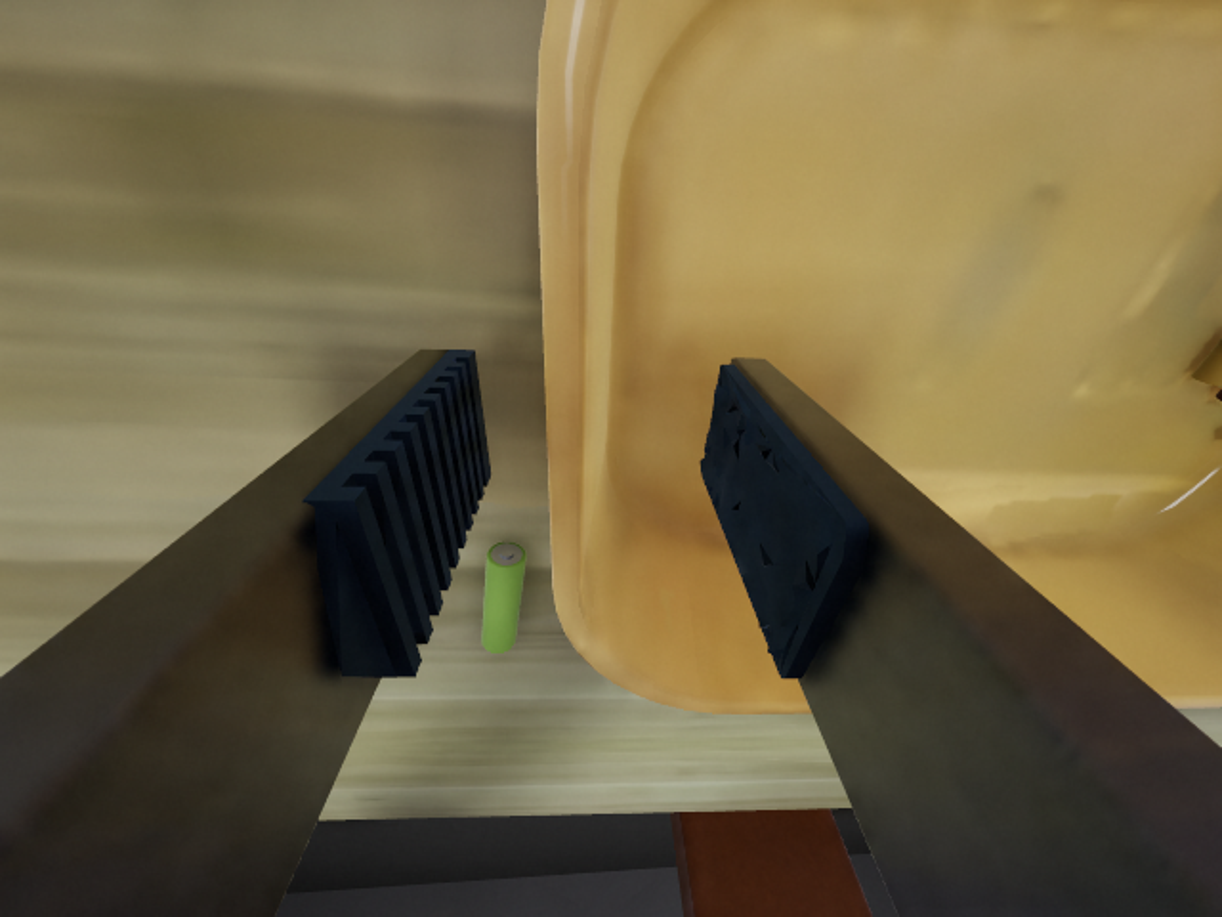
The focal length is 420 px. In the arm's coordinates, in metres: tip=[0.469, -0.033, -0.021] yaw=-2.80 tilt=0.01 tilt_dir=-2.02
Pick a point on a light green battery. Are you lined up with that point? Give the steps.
Light green battery: at (497, 616)
Going straight down, the gripper lands at: (594, 400)
Gap right in the picture: about -0.036 m
Gap up in the picture: about -0.103 m
Picture right, in the arm's axes = (cos(yaw), sin(yaw)) = (cos(-2.80), sin(-2.80)) = (-0.942, -0.335)
Picture up, in the arm's axes = (-sin(yaw), cos(yaw)) = (0.335, -0.942)
Move = gap right * picture right + gap up * picture up = -0.036 * (-0.942, -0.335) + (-0.103) * (0.335, -0.942) = (-0.001, 0.109) m
Target = tip + move = (0.469, -0.033) + (-0.001, 0.109) = (0.468, 0.076) m
Length of the move = sqrt((-0.001)^2 + 0.109^2) = 0.109 m
Lined up (within 0.02 m)? 0.109 >= 0.02, so no
